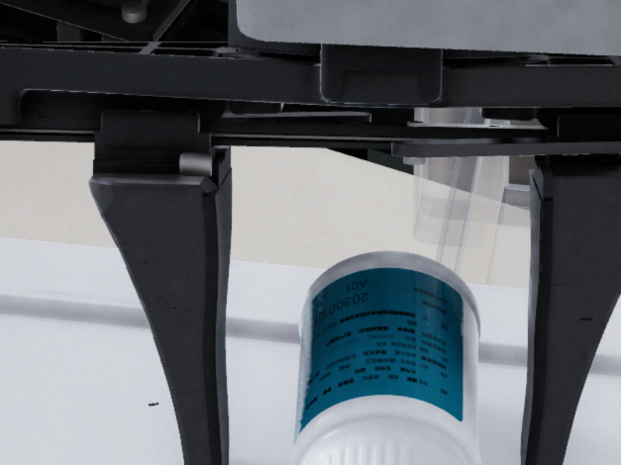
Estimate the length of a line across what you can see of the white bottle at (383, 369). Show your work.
True size ≈ 3.6 cm
Edges: (299, 367), (478, 372)
Size in the image = sqrt((478 - 299)^2 + (372 - 367)^2) = 179 px
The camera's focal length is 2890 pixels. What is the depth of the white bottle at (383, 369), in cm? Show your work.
Distance = focal length * true size / size in the image = 2890 * 3.6 / 179 = 58.1 cm
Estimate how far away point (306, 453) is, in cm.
56.2
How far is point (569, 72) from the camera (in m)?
0.55
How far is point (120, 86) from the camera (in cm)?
55.6
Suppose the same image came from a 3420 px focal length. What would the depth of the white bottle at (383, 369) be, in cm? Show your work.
Distance = focal length * true size / size in the image = 3420 * 3.6 / 179 = 68.8 cm
